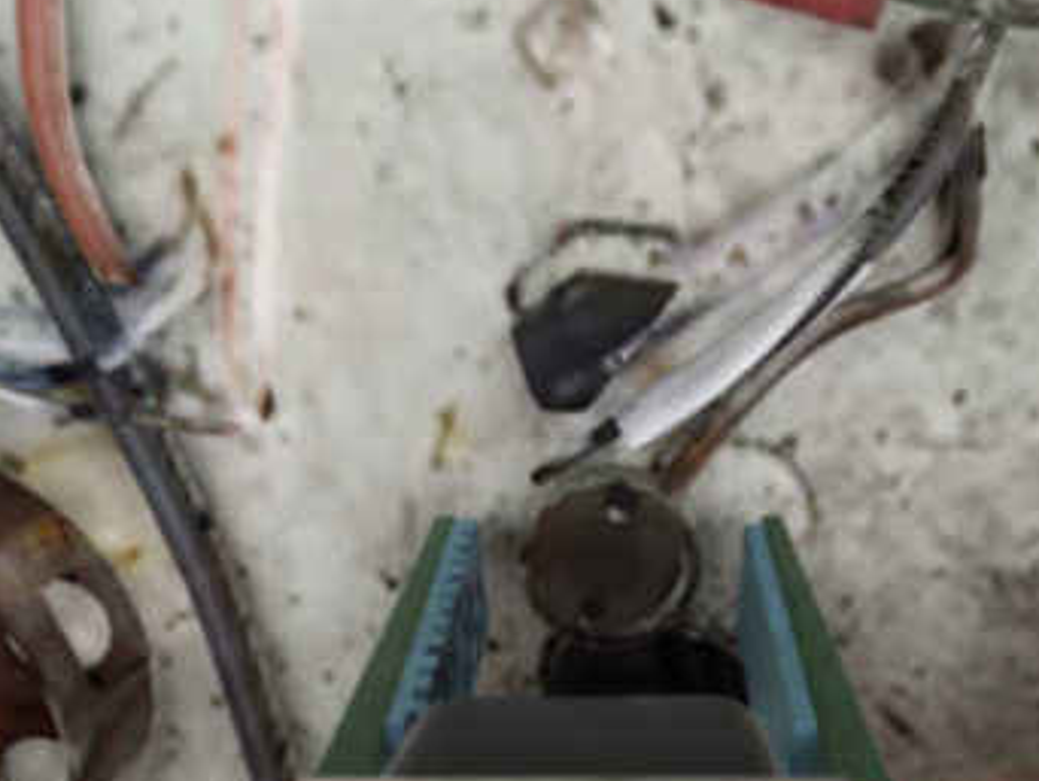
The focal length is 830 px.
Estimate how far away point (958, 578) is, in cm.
16.1
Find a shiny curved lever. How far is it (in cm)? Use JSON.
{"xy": [809, 287], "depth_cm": 12.7}
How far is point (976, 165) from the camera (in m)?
0.135
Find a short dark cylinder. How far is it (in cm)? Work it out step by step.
Pixel: (618, 566)
Opposite edges: (610, 461), (610, 649)
Apparent size = 649 - 461 = 188 px
Actual size ≈ 3.4 cm
Distance from the camera = focal length × actual size / apparent size = 830 × 3.4 / 188 = 15.0 cm
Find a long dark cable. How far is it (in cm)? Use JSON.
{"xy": [59, 253], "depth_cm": 13.9}
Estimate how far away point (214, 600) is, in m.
0.153
